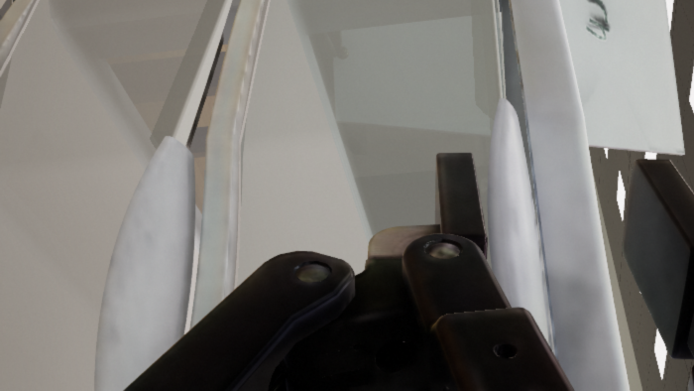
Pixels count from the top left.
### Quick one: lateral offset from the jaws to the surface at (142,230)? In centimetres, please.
Looks like 8.7 cm to the left.

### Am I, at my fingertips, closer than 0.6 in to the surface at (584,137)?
No.

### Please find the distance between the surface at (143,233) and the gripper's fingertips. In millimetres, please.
It's 89 mm.

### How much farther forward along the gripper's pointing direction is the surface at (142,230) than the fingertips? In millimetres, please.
Looks like 9 mm.

